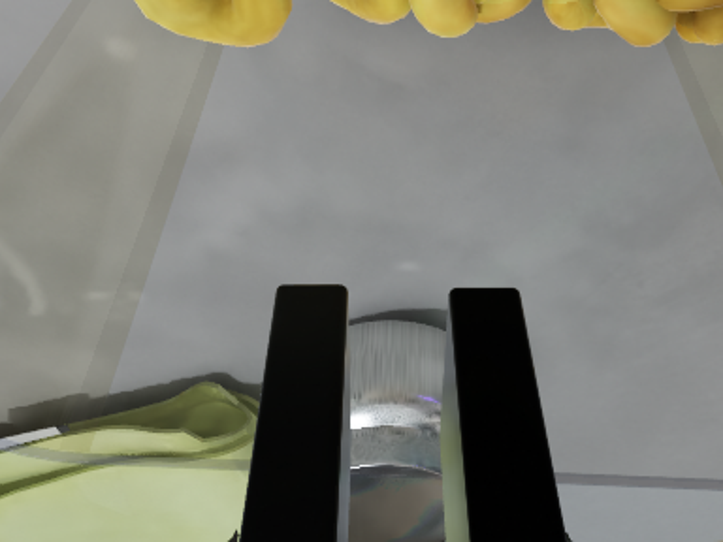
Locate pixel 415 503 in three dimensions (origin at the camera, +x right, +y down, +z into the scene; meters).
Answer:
(0.019, 0.083, 0.299)

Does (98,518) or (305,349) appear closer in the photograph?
(305,349)

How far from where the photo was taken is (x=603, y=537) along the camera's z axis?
0.429 m

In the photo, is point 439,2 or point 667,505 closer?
point 439,2

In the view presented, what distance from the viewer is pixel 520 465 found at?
0.064 m

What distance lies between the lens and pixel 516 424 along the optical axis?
0.222 ft

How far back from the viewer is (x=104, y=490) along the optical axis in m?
0.370

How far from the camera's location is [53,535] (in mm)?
394

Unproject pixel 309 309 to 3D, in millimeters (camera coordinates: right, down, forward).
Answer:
(-5, 4, 78)

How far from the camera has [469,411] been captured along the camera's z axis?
0.226 ft

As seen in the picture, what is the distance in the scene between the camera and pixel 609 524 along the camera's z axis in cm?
41.9

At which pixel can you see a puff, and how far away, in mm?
[706, 31], 178 mm

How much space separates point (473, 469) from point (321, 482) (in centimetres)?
1.2

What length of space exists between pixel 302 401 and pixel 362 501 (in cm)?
24.1

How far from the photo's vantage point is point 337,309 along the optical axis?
0.078 m

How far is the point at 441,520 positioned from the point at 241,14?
0.203 metres

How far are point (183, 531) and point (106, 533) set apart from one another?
3.6 centimetres

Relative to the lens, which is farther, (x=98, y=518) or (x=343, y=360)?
(x=98, y=518)
